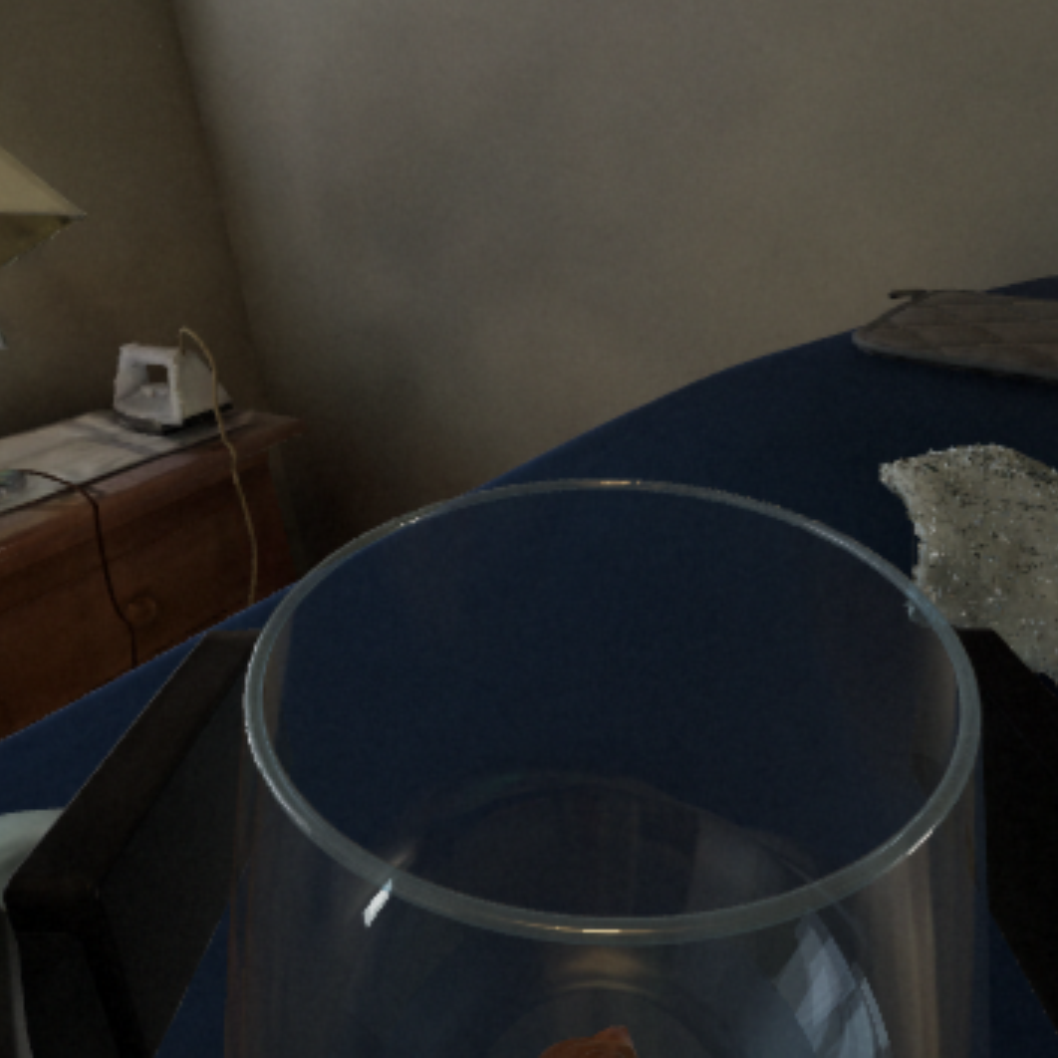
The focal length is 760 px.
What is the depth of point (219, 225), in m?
1.54
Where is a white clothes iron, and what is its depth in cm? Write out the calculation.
Position in the image: (144, 404)
Edges: (164, 346), (164, 435)
Size in pixels = 435 - 346 = 89 px
True size: about 13.8 cm
Distance = focal length * true size / size in pixels = 760 * 13.8 / 89 = 117.8 cm
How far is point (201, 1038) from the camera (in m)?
0.15
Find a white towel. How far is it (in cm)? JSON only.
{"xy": [987, 536], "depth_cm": 22.5}
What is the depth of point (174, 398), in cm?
117.3
